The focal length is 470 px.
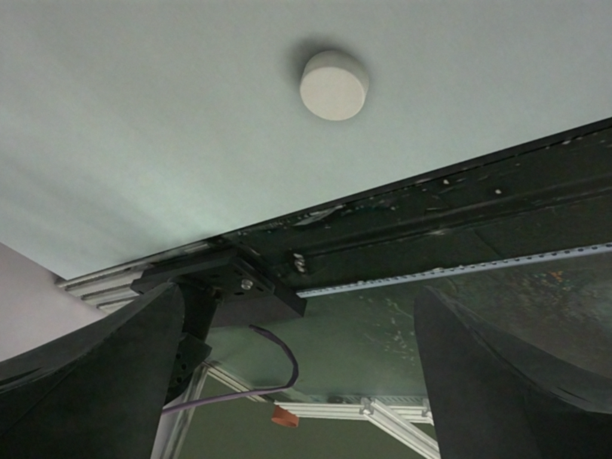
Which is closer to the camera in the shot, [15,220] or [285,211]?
[285,211]

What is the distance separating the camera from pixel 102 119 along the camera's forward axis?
1.271 feet

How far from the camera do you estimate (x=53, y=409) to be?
79mm

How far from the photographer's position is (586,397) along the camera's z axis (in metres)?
0.07

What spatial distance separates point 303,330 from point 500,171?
0.40 meters

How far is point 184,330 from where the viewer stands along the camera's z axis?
1.646 feet

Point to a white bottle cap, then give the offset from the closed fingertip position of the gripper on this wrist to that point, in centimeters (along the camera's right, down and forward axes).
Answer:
(331,81), offset (1.8, -10.8, 14.3)

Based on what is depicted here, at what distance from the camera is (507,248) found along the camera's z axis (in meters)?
0.40

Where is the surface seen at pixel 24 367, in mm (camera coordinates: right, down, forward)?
(-49, 24, 80)

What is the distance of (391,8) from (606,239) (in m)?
0.25

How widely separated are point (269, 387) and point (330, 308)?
0.42 m

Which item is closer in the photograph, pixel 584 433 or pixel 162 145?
pixel 584 433

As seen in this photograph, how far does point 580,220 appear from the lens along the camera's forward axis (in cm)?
35.5

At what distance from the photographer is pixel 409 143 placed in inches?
13.11

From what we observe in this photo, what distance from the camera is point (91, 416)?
0.09 m

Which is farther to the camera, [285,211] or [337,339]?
[337,339]

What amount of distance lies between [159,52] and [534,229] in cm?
31.3

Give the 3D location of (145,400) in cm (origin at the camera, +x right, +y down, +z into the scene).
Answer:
(-4.2, 4.4, 12.1)
